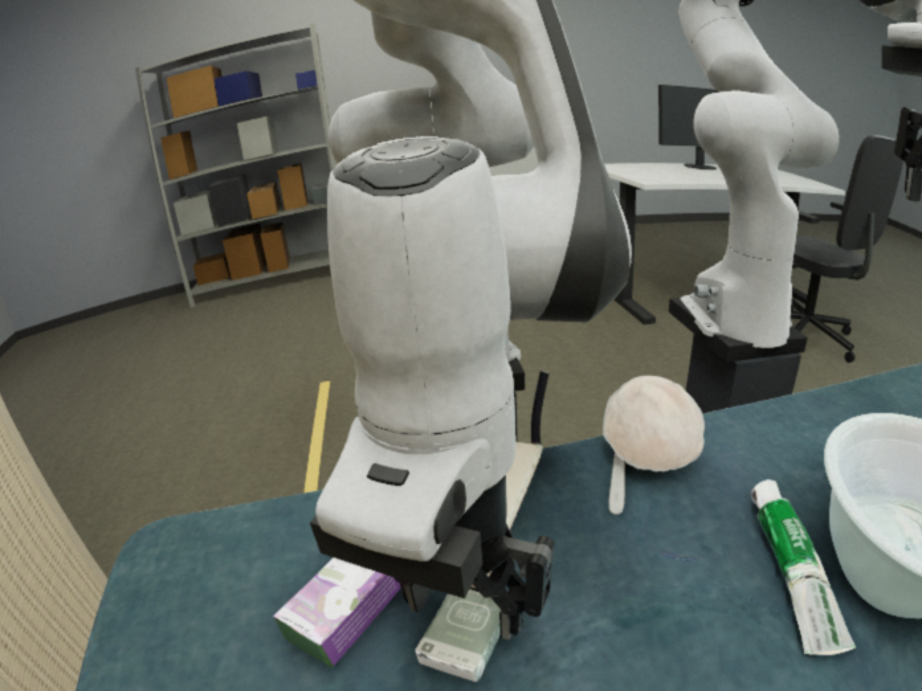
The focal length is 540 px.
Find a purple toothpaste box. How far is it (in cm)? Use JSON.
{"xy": [338, 620], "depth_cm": 41.3}
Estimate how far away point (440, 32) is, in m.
0.462
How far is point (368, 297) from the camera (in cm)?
23.0
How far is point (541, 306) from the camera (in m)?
0.322
